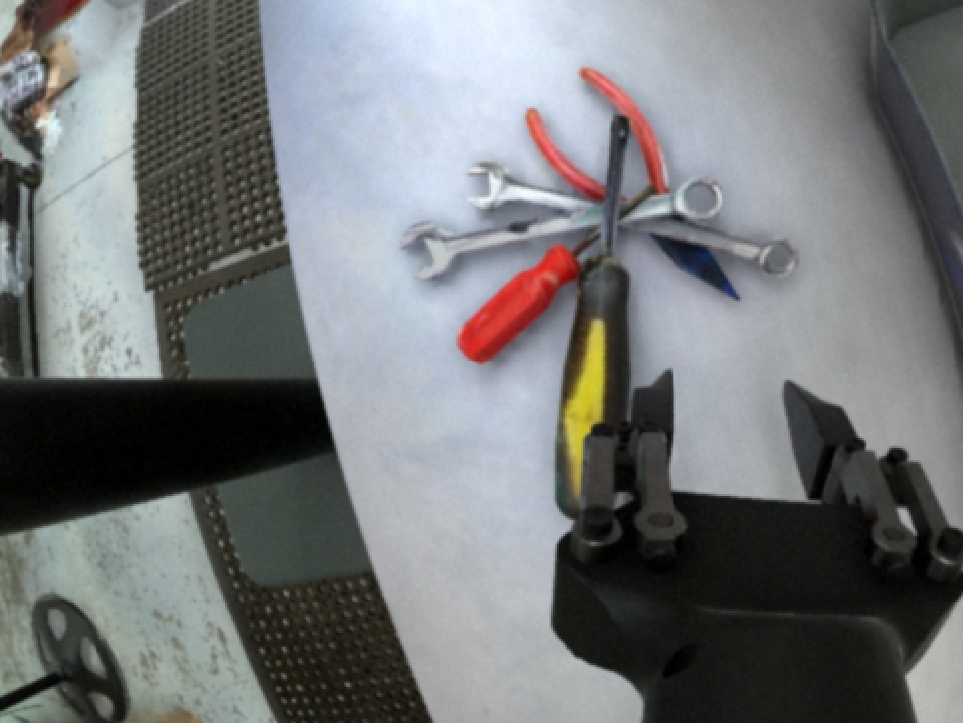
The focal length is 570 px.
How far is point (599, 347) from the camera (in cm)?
23.5
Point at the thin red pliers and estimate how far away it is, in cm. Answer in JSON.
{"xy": [609, 92], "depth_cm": 27.2}
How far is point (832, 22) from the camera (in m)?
0.27
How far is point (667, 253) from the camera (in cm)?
26.7
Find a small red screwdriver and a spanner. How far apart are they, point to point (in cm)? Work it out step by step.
Small red screwdriver: pixel (534, 297), depth ~ 25.4 cm
Spanner: pixel (508, 234), depth ~ 26.8 cm
Offset across the image ~ 3.3 cm
Depth offset = 26.8 - 25.4 = 1.4 cm
Total distance = sqrt(offset across the image**2 + depth offset**2) = sqrt(3.3**2 + 1.4**2) = 3.6 cm
